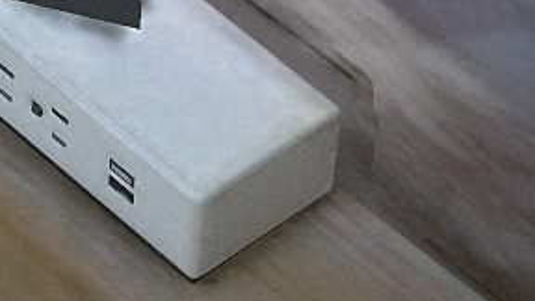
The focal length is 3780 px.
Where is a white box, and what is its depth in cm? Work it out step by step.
Position in the image: (21, 26)
Endpoints: (63, 176), (209, 5)
Apparent size = √((209 - 63)² + (176 - 5)²) = 225 px
True size ≈ 8.2 cm
Depth = focal length × true size / apparent size = 3780 × 8.2 / 225 = 137.8 cm
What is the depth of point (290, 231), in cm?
136.7
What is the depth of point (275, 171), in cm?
133.8
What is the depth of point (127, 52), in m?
1.362
